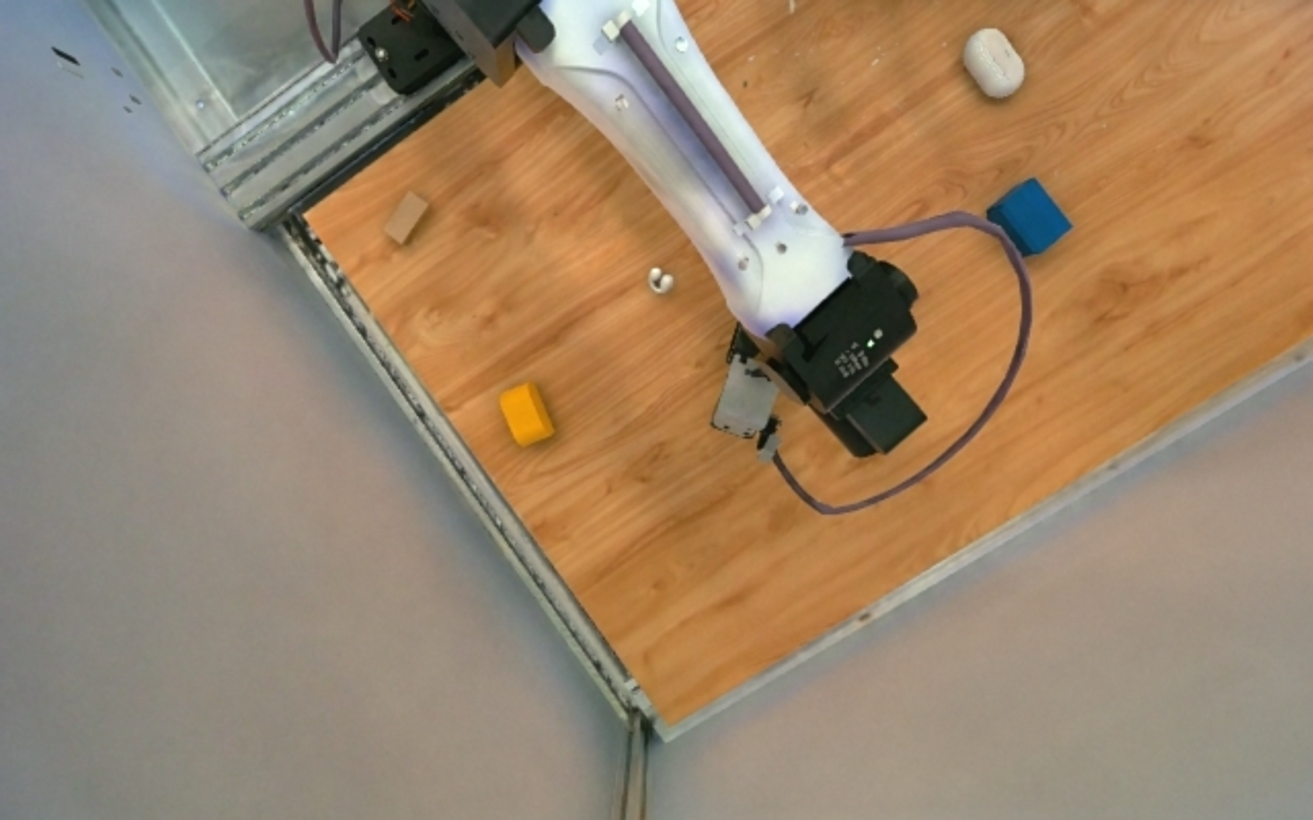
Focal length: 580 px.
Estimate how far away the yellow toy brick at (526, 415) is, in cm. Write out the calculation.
Actual span ≈ 5.8 cm
Opposite edges: (514, 388), (537, 440)
Span in the image = √((537 − 514)² + (440 − 388)²) = 57 px
Depth = focal length × actual span ÷ span in the image = 580 × 5.8 ÷ 57 = 59.0 cm
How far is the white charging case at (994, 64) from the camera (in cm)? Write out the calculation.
Actual span ≈ 6.7 cm
Opposite edges: (973, 34), (1013, 91)
Span in the image = √((1013 − 973)² + (91 − 34)²) = 70 px
Depth = focal length × actual span ÷ span in the image = 580 × 6.7 ÷ 70 = 55.5 cm
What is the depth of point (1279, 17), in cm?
57.5
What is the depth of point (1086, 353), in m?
0.616
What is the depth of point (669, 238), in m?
0.609
